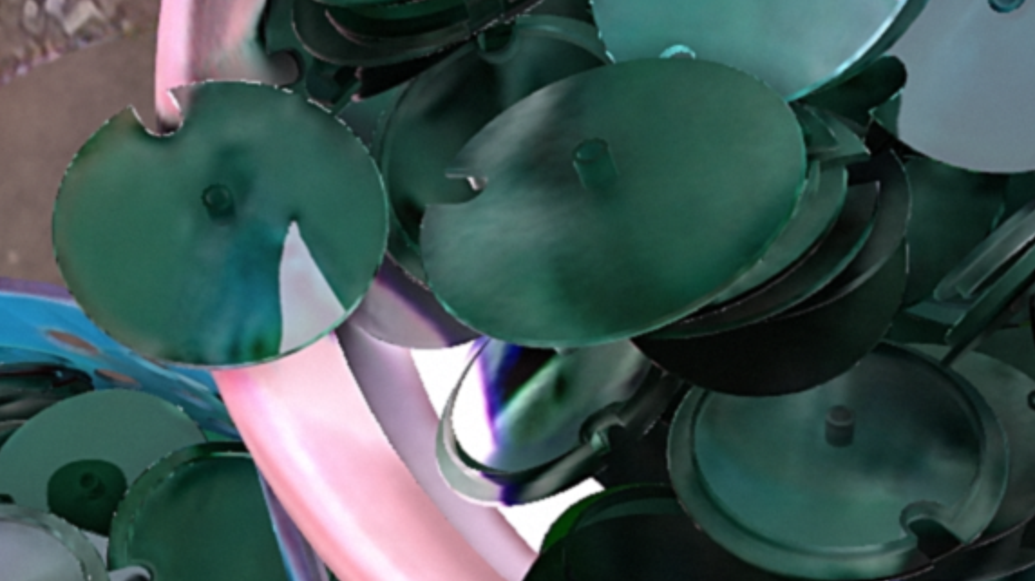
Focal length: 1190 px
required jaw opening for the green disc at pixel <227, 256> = 77 mm
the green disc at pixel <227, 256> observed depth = 279 mm
